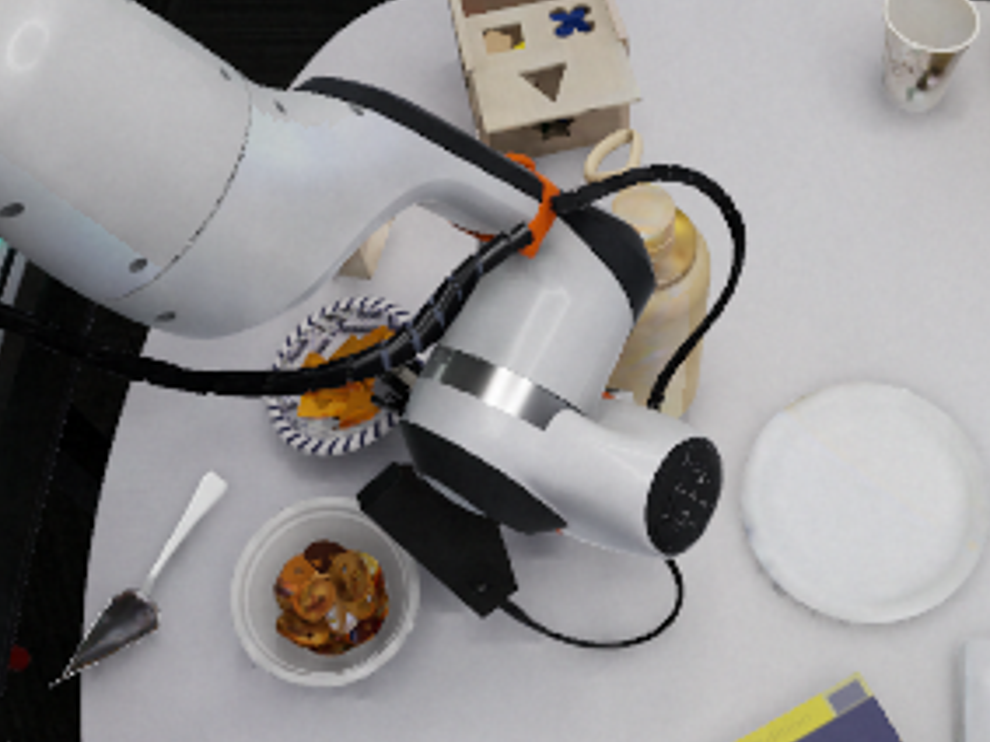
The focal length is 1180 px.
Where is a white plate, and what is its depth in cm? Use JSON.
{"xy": [893, 481], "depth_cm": 92.4}
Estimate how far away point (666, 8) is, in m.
1.167
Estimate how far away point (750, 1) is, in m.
1.169
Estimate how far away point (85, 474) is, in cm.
115.6
